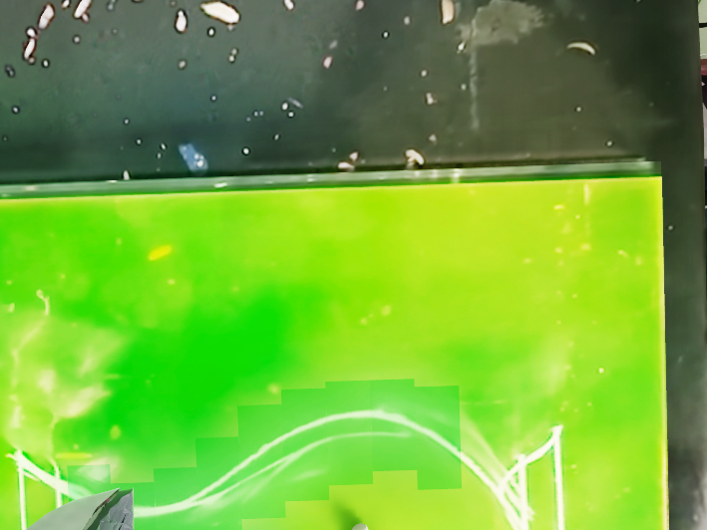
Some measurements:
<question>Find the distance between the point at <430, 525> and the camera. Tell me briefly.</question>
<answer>Roughly 142 mm.</answer>
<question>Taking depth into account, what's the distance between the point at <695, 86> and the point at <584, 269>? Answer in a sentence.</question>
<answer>My estimate is 80 mm.</answer>
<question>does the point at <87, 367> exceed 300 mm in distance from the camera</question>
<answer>No</answer>
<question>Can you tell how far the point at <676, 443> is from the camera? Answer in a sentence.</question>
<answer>It's 154 mm away.</answer>
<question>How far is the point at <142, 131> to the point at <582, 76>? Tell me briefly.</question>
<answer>About 160 mm.</answer>
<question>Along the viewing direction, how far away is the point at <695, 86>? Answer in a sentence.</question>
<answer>I'd estimate 151 mm.</answer>
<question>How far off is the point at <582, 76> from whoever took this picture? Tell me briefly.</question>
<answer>Approximately 149 mm.</answer>
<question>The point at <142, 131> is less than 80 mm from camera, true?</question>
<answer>No</answer>
